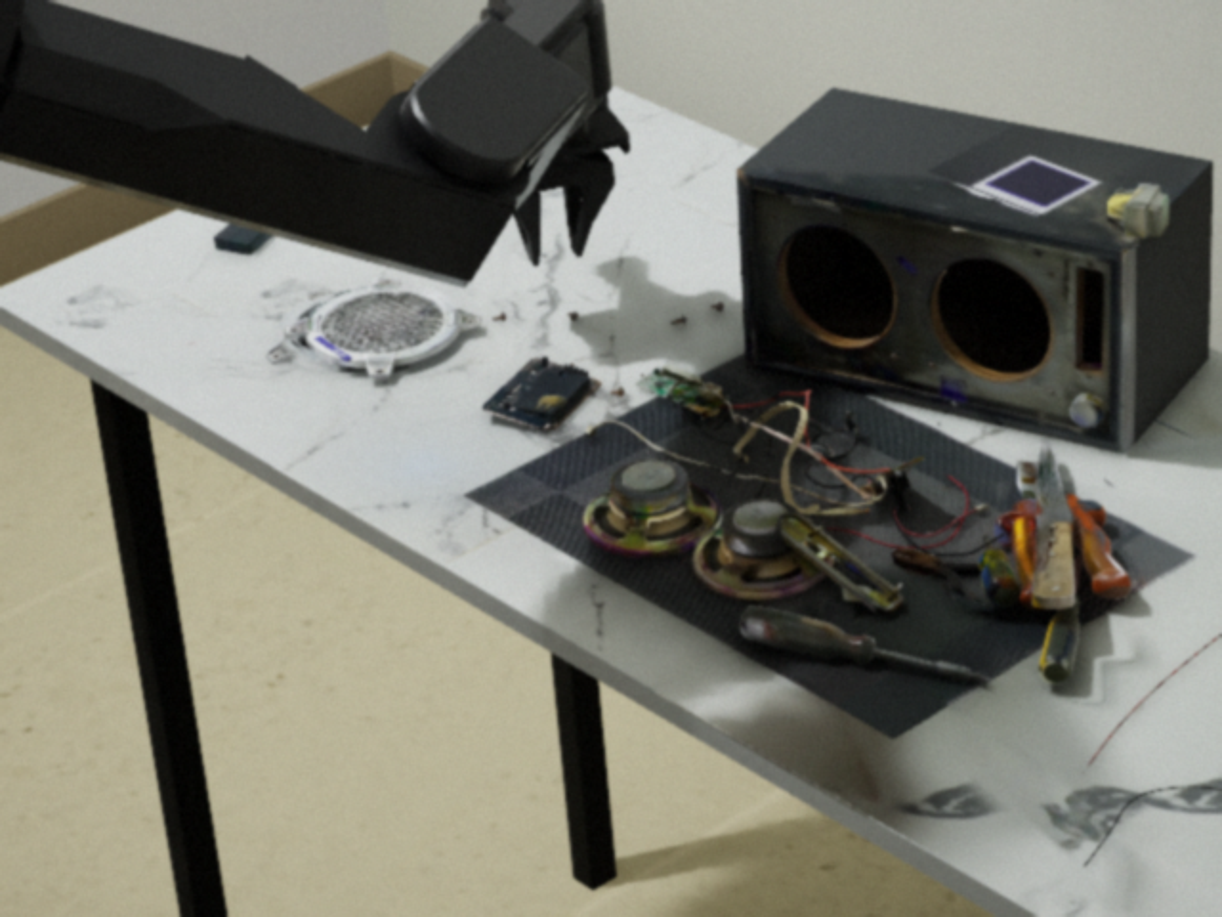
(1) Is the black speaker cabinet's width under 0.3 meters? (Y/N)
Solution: Y.
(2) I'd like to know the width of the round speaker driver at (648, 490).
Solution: Approx. 0.07 meters.
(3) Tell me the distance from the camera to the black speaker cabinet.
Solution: Approx. 2.72 meters.
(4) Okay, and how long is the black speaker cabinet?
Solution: Approx. 0.32 meters.
